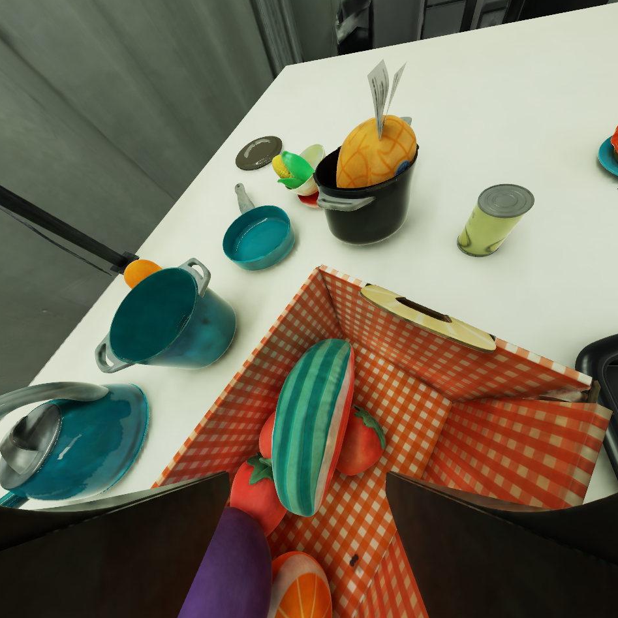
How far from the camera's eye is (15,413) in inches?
13.98

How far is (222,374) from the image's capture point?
0.274m

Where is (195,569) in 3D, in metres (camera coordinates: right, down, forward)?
(-0.038, 0.089, 0.074)

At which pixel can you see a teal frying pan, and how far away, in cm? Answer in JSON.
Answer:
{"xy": [275, 235], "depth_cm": 34.3}

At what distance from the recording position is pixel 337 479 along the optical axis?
0.614 feet

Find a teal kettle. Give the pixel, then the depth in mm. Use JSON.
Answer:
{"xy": [98, 455], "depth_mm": 232}

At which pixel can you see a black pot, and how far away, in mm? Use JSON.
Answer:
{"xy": [376, 210], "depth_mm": 223}

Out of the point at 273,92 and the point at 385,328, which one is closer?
the point at 385,328

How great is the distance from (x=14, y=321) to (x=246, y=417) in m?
0.912

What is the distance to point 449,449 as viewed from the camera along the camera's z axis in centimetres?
15.9

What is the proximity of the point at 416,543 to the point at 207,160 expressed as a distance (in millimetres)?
1405

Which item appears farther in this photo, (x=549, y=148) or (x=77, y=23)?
(x=77, y=23)

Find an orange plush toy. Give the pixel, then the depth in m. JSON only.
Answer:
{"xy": [374, 156], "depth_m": 0.199}

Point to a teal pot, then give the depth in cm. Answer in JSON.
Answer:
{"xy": [192, 338], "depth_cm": 22.6}

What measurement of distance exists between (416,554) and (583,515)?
6.9 centimetres

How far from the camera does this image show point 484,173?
10.95 inches

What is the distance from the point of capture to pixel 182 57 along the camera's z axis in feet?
2.733

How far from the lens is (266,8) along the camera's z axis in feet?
3.527

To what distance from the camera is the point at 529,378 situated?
0.120 metres

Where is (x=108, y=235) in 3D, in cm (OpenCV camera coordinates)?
(-70.7, -26.5, 76.3)

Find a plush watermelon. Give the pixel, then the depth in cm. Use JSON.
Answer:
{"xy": [322, 390], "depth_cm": 14.9}

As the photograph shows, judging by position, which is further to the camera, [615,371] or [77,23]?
[77,23]

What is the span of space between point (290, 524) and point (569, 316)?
12.74 inches
